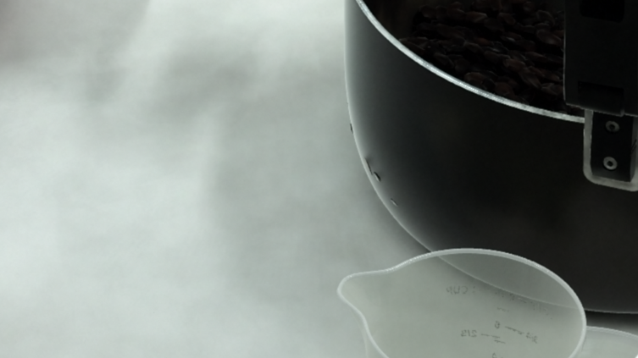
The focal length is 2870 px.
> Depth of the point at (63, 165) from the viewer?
Roughly 1.27 metres.
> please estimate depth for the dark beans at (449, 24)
The depth is 1.32 metres.
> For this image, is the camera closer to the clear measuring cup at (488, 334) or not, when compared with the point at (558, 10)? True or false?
True
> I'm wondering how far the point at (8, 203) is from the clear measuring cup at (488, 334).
Approximately 0.25 metres.
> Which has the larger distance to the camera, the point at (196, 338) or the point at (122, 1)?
That would be the point at (122, 1).
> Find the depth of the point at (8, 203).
Close to 1.25 metres.
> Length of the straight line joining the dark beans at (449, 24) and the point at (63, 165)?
Around 0.19 metres.
